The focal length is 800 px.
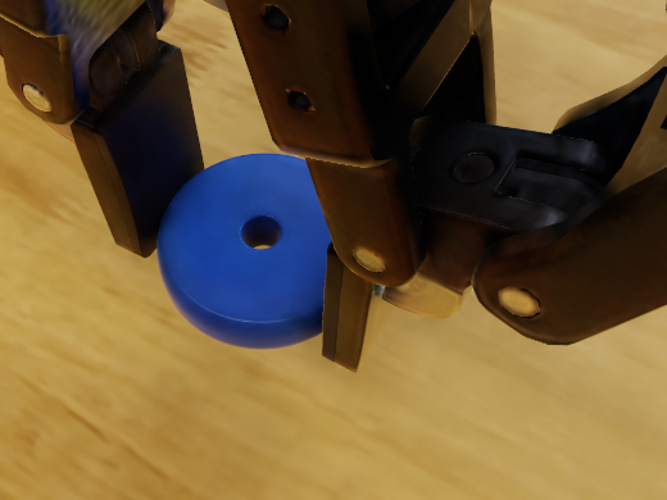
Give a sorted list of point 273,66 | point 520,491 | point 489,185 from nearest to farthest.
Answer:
point 273,66 → point 489,185 → point 520,491

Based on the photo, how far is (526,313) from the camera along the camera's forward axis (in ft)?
0.300

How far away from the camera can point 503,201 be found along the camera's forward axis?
9.2cm

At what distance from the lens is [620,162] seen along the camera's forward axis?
0.309ft

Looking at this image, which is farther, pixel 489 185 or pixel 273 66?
pixel 489 185

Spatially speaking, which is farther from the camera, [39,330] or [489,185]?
[39,330]

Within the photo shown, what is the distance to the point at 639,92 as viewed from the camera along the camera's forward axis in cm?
8.9

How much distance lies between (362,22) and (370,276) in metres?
0.041

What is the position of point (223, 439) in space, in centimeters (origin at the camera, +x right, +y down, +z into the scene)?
(-2.3, 4.0, 16.8)

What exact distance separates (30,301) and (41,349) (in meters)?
0.013

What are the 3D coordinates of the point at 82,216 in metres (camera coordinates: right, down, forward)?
(-0.062, -0.008, 0.195)

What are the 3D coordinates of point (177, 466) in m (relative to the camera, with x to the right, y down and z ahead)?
(-0.033, 0.045, 0.165)

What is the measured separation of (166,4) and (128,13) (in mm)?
12

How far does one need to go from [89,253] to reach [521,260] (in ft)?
0.430

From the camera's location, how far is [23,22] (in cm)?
9.0

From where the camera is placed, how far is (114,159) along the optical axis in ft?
0.406

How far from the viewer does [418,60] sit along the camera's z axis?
81 millimetres

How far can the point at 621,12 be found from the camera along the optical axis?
23.0cm

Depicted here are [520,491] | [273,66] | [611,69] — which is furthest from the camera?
[611,69]

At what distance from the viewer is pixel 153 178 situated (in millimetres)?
137

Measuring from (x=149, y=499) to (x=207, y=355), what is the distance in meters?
0.033

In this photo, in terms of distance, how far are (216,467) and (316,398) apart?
0.026 m

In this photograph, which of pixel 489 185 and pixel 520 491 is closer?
pixel 489 185
